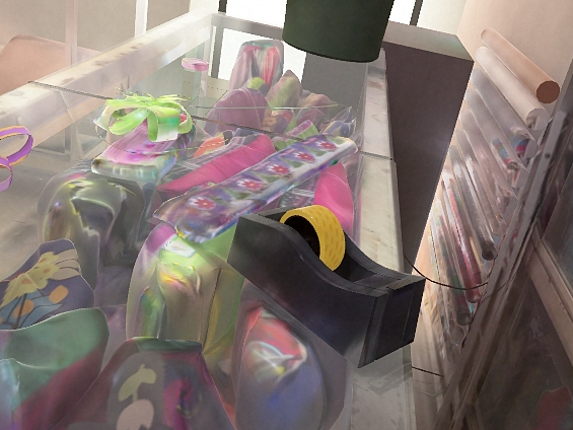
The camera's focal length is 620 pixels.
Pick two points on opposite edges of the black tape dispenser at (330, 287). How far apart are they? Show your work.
Physical size ≈ 15.0 cm
Endpoints: (234, 233), (414, 335)
Size in the image = √((414 - 234)² + (335 - 233)²) = 207 px
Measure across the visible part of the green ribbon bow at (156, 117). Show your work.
Physical size ≈ 9.7 cm
Endpoints: (98, 115), (191, 119)
Size in the image = √((191 - 98)² + (119 - 115)²) = 93 px
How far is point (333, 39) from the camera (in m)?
1.220
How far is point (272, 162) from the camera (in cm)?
64.1
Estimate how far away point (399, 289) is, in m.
0.387
